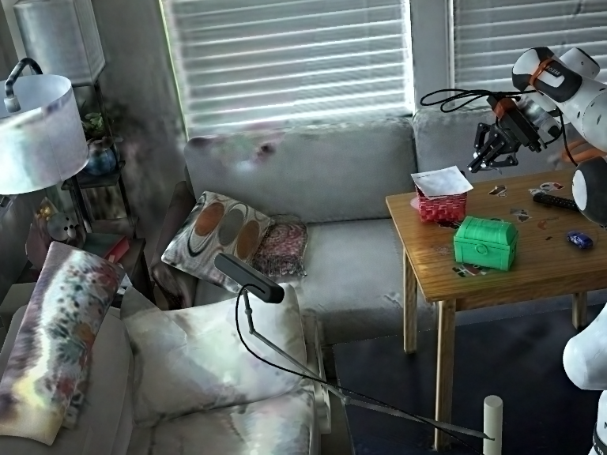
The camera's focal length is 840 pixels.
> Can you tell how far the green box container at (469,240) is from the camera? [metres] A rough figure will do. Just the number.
2.0
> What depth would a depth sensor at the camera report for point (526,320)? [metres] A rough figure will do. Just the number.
2.7
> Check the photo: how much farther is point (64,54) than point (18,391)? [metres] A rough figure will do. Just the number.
0.8
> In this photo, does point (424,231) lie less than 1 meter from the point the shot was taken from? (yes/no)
No.
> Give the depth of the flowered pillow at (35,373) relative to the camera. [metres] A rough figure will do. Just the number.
2.3
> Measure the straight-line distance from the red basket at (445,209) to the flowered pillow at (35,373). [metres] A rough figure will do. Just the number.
1.2
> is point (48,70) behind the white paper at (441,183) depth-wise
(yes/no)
Yes.
